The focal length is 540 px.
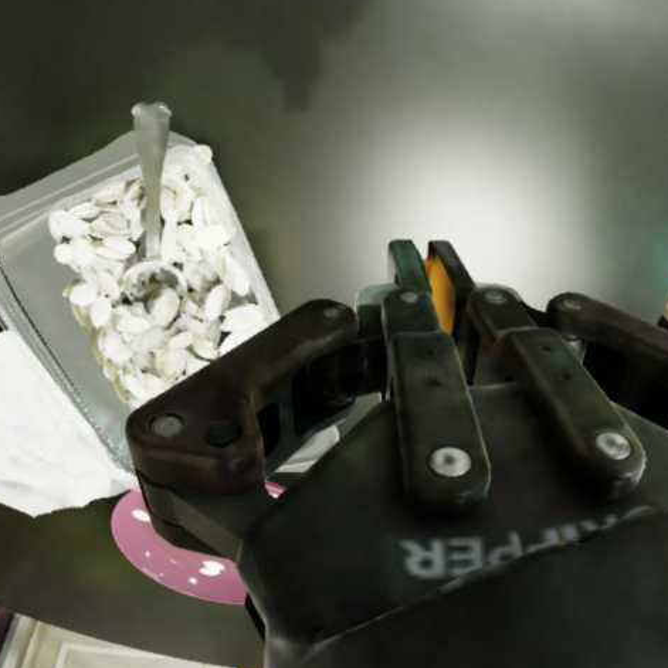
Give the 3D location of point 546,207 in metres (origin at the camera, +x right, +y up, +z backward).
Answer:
(0.117, 0.067, -0.273)

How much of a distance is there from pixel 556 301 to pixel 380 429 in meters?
0.059

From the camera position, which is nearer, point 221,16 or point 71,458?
point 221,16

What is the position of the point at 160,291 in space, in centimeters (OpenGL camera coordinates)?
(-9.8, 2.3, -29.2)

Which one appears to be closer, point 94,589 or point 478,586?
point 478,586

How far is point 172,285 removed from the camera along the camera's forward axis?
0.944ft

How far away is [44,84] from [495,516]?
278mm

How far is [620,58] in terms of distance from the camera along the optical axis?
0.227 meters

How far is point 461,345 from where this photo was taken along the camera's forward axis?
13.3 centimetres

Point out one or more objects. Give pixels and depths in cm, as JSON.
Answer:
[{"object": "clear plastic box", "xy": [105, 433], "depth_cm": 28.0}, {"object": "spoon", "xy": [156, 126], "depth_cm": 17.0}]

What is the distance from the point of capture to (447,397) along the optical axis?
3.30 inches

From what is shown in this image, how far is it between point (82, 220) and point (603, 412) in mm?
257

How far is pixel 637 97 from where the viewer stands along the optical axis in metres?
0.238

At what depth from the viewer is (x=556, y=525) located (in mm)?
68

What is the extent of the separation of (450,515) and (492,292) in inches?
2.67

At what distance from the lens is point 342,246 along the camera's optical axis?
11.14 inches

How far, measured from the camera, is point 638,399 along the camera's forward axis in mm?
111

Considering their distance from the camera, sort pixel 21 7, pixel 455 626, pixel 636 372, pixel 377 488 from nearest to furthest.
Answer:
pixel 455 626 → pixel 377 488 → pixel 636 372 → pixel 21 7
